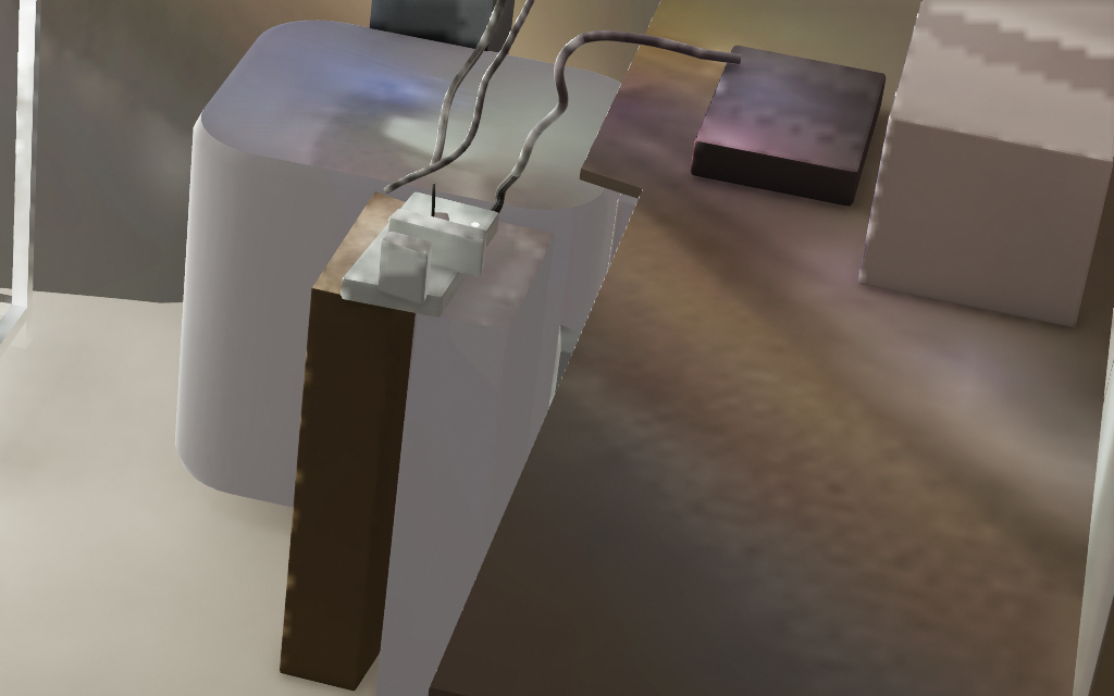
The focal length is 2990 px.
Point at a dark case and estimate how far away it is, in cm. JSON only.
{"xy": [806, 124], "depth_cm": 273.6}
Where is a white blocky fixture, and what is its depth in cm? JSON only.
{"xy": [421, 249], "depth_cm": 282.9}
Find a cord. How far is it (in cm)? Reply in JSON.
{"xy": [466, 143], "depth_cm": 283.9}
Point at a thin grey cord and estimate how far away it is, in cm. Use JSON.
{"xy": [689, 50], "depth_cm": 281.0}
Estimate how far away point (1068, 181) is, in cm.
247.2
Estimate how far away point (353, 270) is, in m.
2.901
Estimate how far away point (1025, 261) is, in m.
2.515
